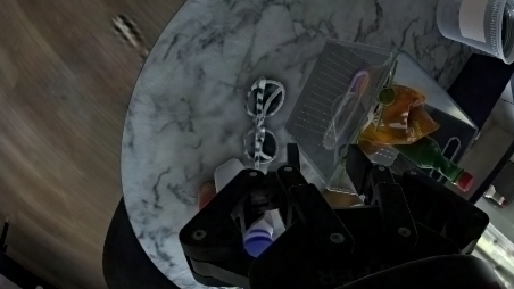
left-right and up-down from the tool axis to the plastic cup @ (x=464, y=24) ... right 25.9 cm, then up 14.1 cm
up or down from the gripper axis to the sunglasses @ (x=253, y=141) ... down
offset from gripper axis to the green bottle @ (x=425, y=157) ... right 17.5 cm, then down 6.1 cm
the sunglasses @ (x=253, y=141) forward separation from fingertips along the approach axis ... 13.5 cm
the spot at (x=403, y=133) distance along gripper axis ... 10.4 cm
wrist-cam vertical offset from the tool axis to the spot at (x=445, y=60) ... up 7.6 cm
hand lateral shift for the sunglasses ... left 6.6 cm
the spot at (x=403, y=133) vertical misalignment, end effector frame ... down 2.4 cm
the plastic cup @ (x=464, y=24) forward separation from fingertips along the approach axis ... 15.2 cm
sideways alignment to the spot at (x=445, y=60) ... right 29.2 cm
